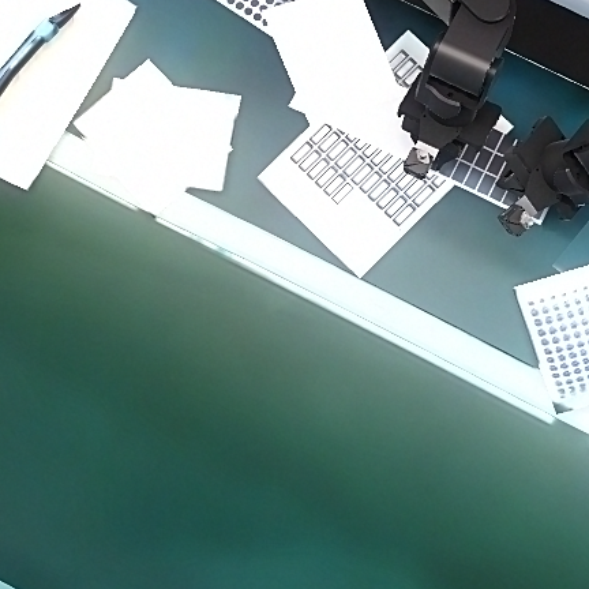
The distance between the lens and the spot at pixel (190, 509) is 8 ft.
The distance between the lens and the white paper sheet at (349, 55) is 9 ft.
In this image, the depth of the white frame sticker sheet at (310, 184) is roughly 9 ft.
In camera coordinates, the spot at pixel (59, 149) has a depth of 9 ft.
The spot at pixel (172, 197) sits 9 ft from the camera.
